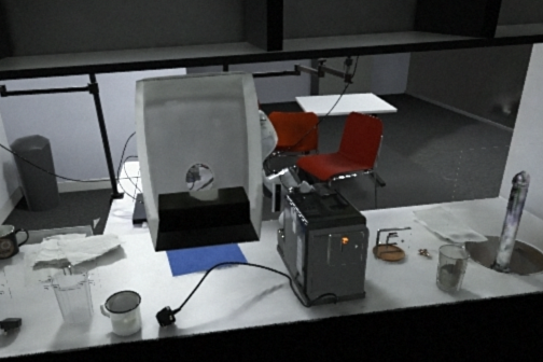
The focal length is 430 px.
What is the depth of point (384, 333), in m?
1.186
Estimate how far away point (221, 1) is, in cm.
106.1
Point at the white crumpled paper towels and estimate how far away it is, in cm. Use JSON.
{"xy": [98, 245], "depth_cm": 152.7}
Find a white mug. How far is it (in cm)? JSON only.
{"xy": [127, 315], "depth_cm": 109.8}
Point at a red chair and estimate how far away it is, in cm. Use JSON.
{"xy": [366, 139], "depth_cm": 342.2}
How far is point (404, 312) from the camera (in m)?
1.165
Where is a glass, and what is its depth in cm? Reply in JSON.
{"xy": [447, 278], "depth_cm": 120.1}
